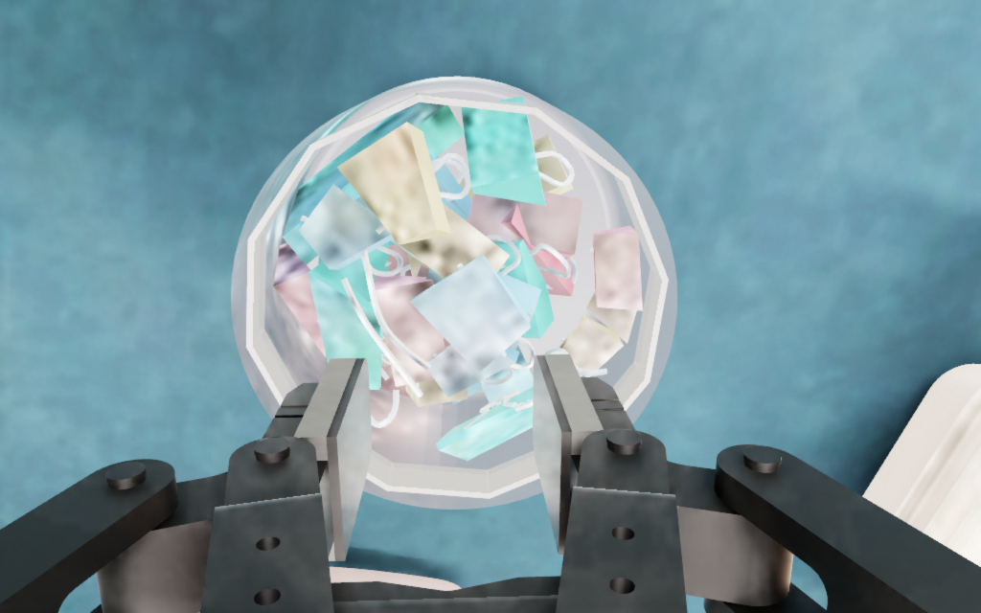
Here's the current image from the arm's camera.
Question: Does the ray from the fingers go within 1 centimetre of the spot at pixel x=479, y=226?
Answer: No.

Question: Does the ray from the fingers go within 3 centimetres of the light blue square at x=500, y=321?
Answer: Yes.

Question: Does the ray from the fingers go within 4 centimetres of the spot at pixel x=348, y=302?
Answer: Yes.

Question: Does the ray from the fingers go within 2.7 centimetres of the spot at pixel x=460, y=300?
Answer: Yes.

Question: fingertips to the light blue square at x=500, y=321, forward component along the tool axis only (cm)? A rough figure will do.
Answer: ~4 centimetres.

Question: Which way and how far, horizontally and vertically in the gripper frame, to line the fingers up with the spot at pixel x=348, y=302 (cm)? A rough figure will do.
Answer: 2 centimetres to the left and 1 centimetre up.

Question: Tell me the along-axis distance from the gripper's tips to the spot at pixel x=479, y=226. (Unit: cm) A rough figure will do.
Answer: ~6 centimetres.

